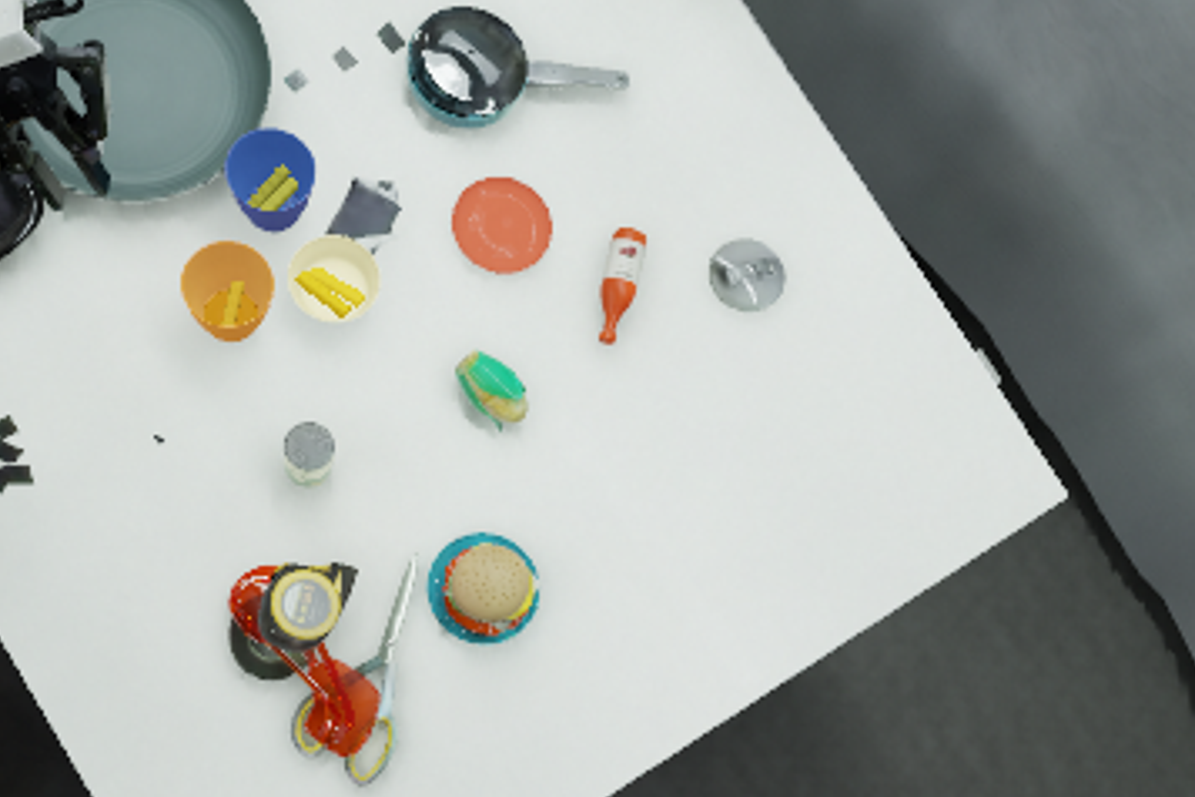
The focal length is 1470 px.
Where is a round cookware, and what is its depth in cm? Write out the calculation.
Pixel: (450, 51)
Edges: (415, 34), (521, 87)
Size in the image = √((521 - 415)² + (87 - 34)²) = 119 px
Real size ≈ 11.0 cm
Depth = focal length × real size / size in the image = 1470 × 11.0 / 119 = 135.9 cm
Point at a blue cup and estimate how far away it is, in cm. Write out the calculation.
Pixel: (252, 155)
Edges: (252, 224), (283, 131)
Size in the image = √((283 - 252)² + (224 - 131)²) = 98 px
Real size ≈ 8.5 cm
Depth = focal length × real size / size in the image = 1470 × 8.5 / 98 = 127.5 cm
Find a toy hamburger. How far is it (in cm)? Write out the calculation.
Pixel: (487, 597)
Edges: (462, 556), (521, 615)
Size in the image = √((521 - 462)² + (615 - 556)²) = 83 px
Real size ≈ 7.2 cm
Depth = focal length × real size / size in the image = 1470 × 7.2 / 83 = 127.5 cm
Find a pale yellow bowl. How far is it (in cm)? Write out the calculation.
Pixel: (336, 249)
Edges: (287, 277), (380, 277)
Size in the image = 380 - 287 = 93 px
Real size ≈ 8.3 cm
Depth = focal length × real size / size in the image = 1470 × 8.3 / 93 = 131.2 cm
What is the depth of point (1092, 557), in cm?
223.2
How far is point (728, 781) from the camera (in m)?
2.09
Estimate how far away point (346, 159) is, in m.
1.36
